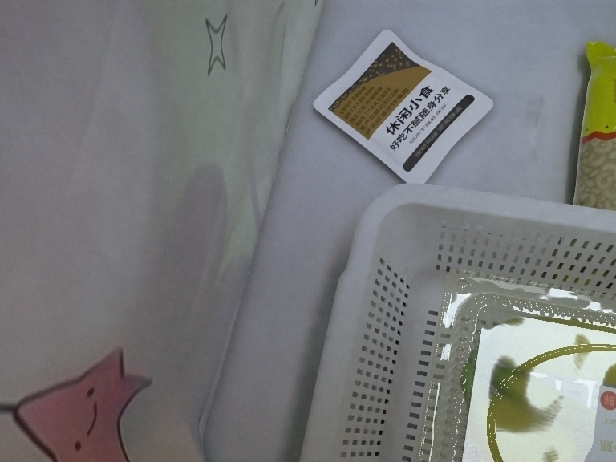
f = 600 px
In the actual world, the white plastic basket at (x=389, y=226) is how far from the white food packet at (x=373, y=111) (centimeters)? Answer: Approximately 15.1 centimetres.
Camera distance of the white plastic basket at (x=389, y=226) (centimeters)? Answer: Approximately 38.6 centimetres.
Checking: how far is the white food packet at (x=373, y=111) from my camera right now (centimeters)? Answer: Approximately 50.1 centimetres.
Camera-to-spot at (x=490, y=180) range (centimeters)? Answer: Approximately 47.9 centimetres.
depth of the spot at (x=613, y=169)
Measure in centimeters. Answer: Approximately 42.4 centimetres.
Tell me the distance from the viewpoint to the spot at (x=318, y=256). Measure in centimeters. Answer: Approximately 48.8 centimetres.
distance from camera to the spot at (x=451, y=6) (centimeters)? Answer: Approximately 53.1 centimetres.
